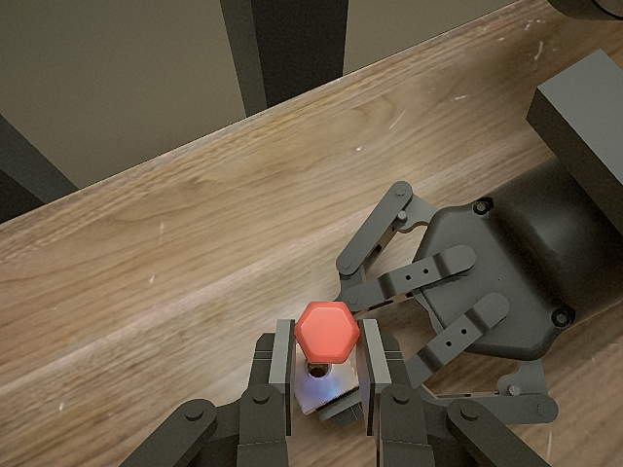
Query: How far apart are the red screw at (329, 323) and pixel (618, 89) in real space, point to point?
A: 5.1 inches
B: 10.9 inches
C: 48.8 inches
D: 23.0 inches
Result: A
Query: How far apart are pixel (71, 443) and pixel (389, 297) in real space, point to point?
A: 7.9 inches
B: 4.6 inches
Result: A
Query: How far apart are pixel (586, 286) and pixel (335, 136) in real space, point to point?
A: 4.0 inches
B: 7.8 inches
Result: B
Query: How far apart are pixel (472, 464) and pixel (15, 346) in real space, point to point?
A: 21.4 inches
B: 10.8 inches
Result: B
